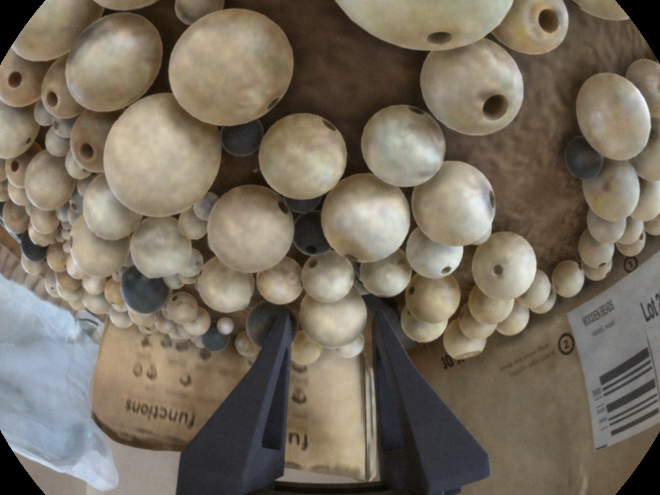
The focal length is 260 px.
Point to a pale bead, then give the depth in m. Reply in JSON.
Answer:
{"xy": [262, 234], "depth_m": 0.064}

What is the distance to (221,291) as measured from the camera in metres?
0.092

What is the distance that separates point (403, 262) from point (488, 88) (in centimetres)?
6.4

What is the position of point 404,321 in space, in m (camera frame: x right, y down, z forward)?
(0.037, 0.037, 0.121)

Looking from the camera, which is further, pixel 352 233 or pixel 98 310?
pixel 98 310

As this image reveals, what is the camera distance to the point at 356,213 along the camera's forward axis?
0.059 metres

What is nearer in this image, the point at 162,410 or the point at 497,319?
the point at 497,319

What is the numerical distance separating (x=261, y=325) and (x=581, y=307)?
0.175 meters

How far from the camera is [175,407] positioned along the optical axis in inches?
5.75

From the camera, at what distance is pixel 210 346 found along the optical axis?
15.9cm

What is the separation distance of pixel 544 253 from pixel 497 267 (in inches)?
1.89

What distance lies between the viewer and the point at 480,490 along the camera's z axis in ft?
0.304

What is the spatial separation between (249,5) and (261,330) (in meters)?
0.124

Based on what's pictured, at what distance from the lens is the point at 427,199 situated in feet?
0.194

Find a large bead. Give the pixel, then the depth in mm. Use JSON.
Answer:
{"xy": [361, 229], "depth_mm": 60}

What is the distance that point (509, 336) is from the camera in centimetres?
13.2

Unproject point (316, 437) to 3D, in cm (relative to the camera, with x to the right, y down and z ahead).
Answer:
(-0.9, 13.0, 14.5)

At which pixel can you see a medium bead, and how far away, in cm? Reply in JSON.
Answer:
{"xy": [409, 142], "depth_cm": 4.6}

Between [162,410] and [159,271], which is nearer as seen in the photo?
[159,271]

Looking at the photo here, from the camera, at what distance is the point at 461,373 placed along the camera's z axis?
15.2 centimetres
